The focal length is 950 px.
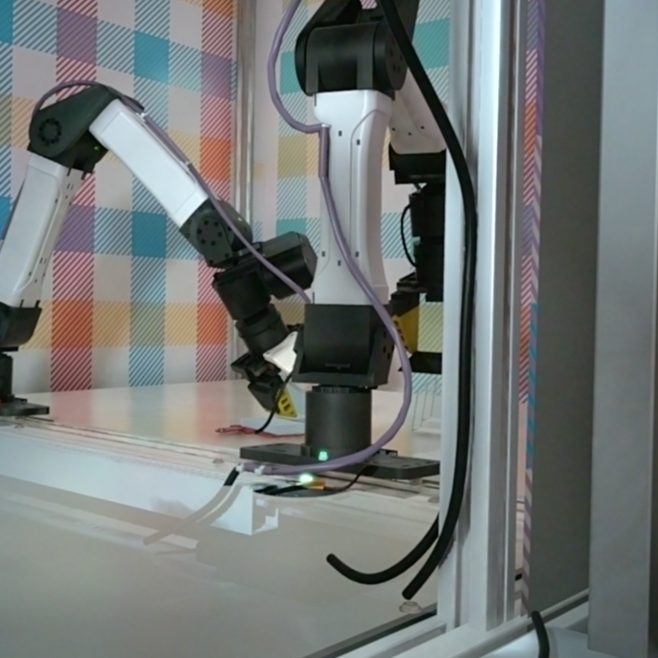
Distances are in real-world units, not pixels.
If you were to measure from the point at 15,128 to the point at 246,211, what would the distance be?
55.4cm

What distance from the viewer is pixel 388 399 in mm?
1628

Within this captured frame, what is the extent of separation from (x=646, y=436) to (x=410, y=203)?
0.686 meters

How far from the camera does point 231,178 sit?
204.4cm

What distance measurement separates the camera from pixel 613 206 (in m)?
0.437

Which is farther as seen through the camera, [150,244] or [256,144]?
[256,144]

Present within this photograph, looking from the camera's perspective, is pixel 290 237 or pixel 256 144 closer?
pixel 290 237

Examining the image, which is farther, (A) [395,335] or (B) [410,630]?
(A) [395,335]

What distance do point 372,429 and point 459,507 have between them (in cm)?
75.8

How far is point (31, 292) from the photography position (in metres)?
1.249

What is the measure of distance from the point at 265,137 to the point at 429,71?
1.392ft

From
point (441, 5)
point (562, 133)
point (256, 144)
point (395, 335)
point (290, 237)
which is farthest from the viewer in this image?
point (256, 144)

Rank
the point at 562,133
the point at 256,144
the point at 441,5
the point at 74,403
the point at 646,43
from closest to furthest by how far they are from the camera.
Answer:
the point at 646,43
the point at 562,133
the point at 74,403
the point at 441,5
the point at 256,144

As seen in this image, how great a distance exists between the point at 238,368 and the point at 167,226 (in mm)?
799

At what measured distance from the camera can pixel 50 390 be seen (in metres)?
1.714

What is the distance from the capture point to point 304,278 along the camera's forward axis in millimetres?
1124

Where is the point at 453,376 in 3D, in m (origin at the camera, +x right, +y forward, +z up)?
(0.064, 0.487, -0.024)

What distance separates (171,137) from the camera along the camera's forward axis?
75.30 inches

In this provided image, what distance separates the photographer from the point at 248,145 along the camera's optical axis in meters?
2.044

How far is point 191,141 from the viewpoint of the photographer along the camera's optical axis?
1953 millimetres

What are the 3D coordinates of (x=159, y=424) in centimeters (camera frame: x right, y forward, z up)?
(-22.1, 123.7, -12.5)

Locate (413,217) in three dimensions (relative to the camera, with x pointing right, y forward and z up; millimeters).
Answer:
(100, 1122, 132)

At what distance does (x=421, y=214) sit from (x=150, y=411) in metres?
0.522
